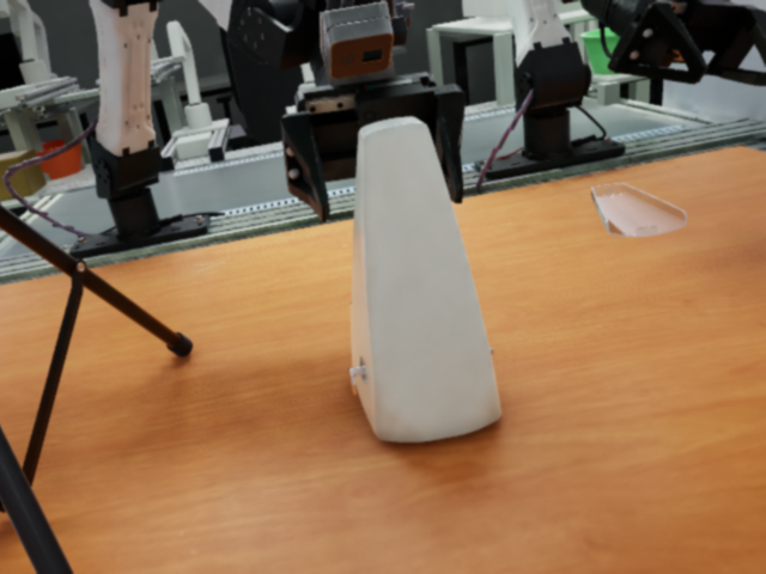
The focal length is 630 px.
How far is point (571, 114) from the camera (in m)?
1.216
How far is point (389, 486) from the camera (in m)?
0.380
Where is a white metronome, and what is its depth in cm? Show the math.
Location: (399, 173)
Edge pixels: (368, 124), (438, 438)
Size in the image = √((438 − 368)² + (438 − 124)²) = 322 px
Physical size ≈ 20.2 cm
Distance = focal length × physical size ÷ size in the image = 630 × 20.2 ÷ 322 = 39.5 cm
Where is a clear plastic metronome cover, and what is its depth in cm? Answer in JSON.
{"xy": [639, 209], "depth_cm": 69.6}
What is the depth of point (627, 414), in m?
0.401
